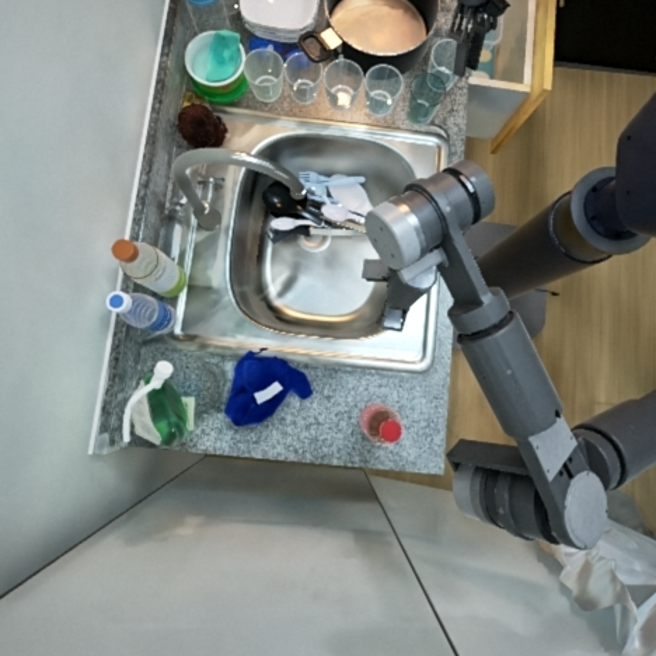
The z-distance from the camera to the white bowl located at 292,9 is 103.6 cm.
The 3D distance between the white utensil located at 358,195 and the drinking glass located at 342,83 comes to 24.6 cm.
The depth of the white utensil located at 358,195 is 117.7 cm.
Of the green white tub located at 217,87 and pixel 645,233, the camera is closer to pixel 645,233.
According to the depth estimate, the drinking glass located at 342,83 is 104.8 cm from the camera.
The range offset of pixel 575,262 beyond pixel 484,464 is 57.4 cm.
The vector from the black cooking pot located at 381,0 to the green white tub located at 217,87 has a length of 42.3 cm.
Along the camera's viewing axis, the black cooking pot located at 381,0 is 108.4 cm out.
